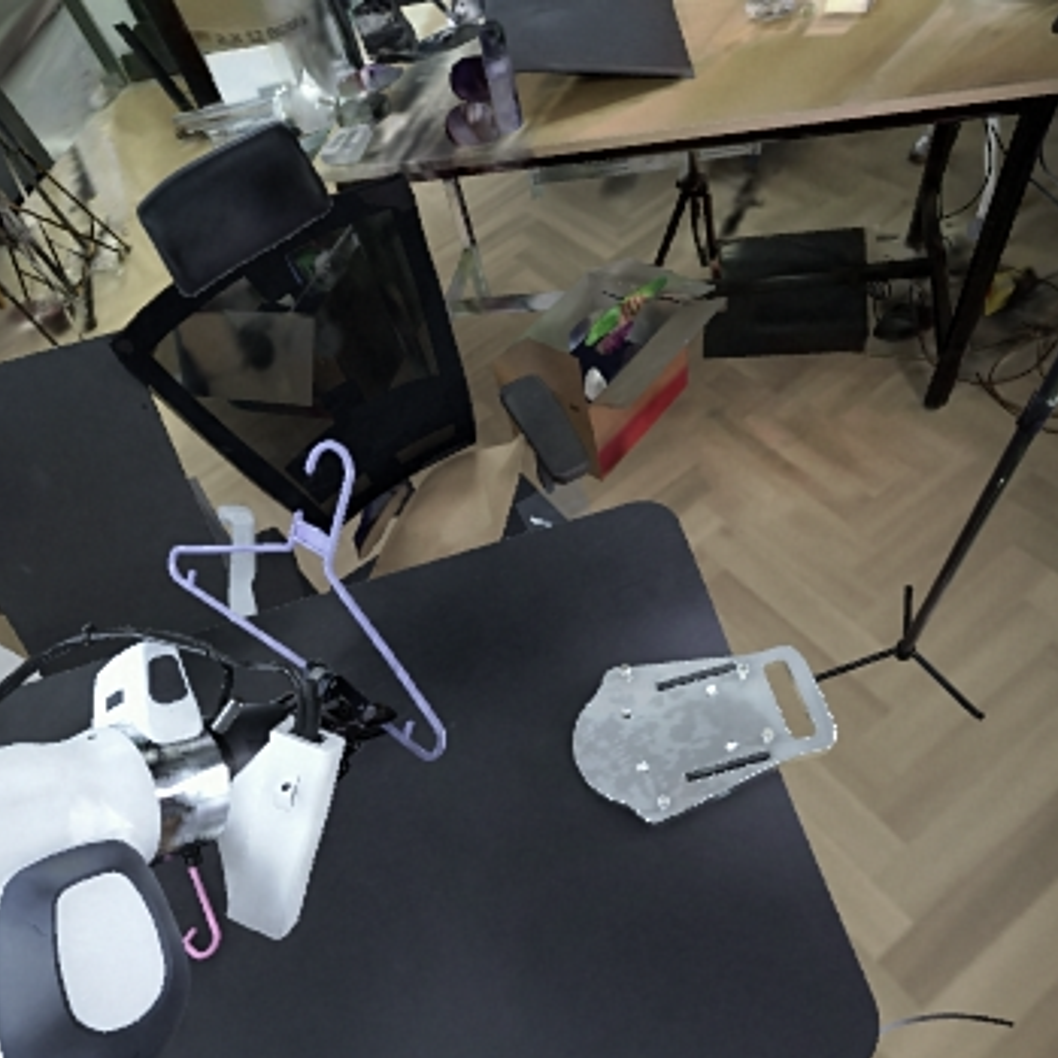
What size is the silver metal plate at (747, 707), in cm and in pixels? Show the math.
True span ~ 28.1 cm
Edge pixels: (582, 771), (809, 671)
Span in pixels = sqrt((809 - 582)**2 + (771 - 671)**2) = 248 px
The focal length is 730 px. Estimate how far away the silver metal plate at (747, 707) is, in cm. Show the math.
Depth = focal length * true span / span in pixels = 730 * 28.1 / 248 = 82.7 cm
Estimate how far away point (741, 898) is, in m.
0.746
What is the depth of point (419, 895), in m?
0.816
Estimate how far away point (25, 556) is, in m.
1.301
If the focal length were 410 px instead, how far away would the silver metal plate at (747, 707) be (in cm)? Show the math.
Depth = focal length * true span / span in pixels = 410 * 28.1 / 248 = 46.5 cm
